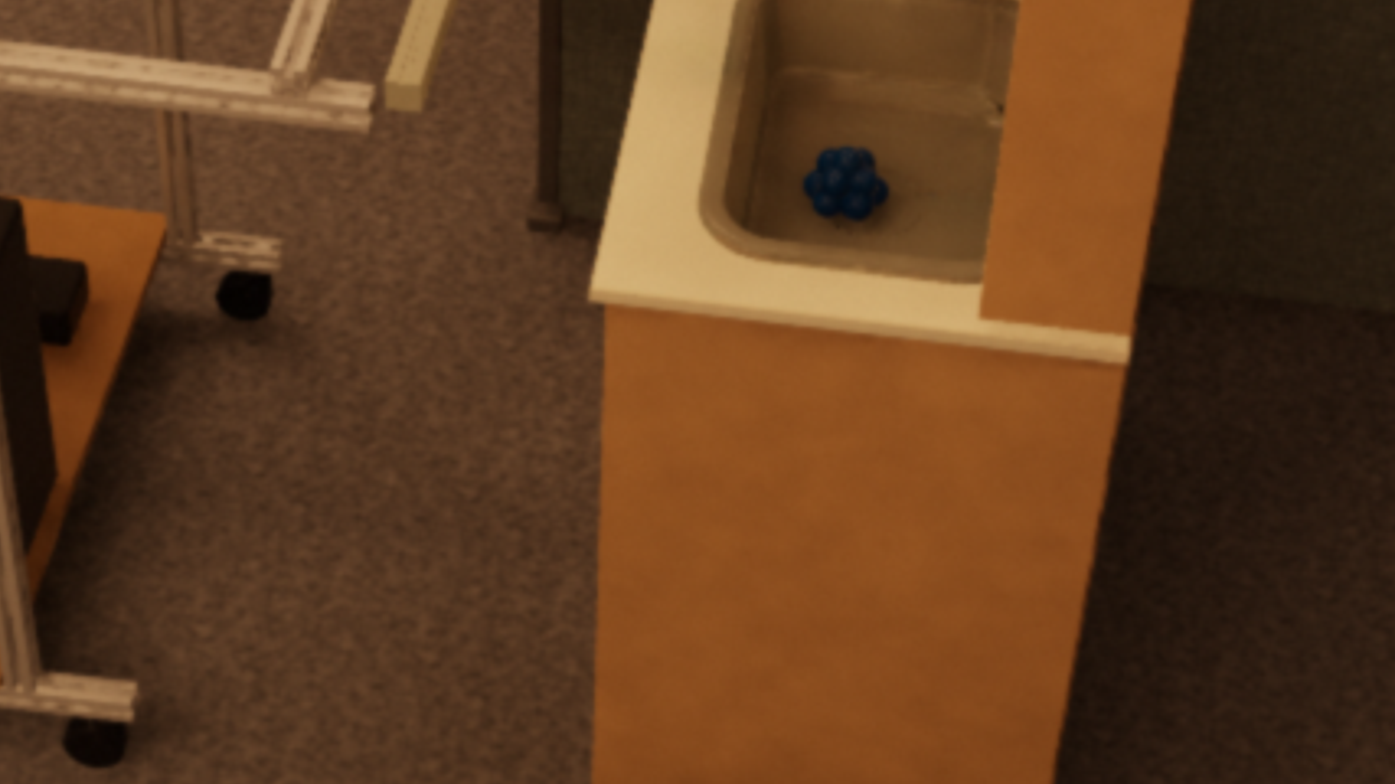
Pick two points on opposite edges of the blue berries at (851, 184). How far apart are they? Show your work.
True size ≈ 4.7 cm
Edge pixels: (804, 184), (888, 184)
Size in pixels = 888 - 804 = 84 px
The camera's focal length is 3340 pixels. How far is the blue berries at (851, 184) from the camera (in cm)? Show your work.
Distance = focal length × true size / size in pixels = 3340 × 4.7 / 84 = 186.9 cm
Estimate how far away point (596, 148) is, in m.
2.646
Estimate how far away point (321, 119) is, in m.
1.846
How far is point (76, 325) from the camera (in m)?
2.431
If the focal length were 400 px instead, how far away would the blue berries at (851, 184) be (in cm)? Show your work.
Distance = focal length × true size / size in pixels = 400 × 4.7 / 84 = 22.4 cm
